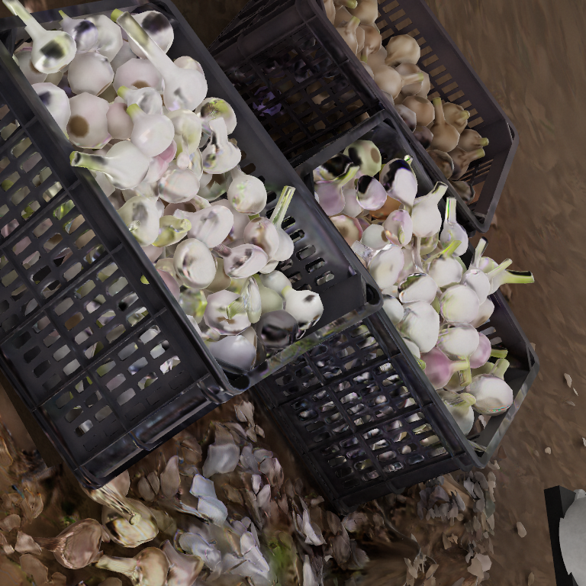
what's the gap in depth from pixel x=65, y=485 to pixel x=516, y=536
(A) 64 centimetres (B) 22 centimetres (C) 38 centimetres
A
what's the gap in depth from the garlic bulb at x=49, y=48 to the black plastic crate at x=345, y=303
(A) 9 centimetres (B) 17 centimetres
B
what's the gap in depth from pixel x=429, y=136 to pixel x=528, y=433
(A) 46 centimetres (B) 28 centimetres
B
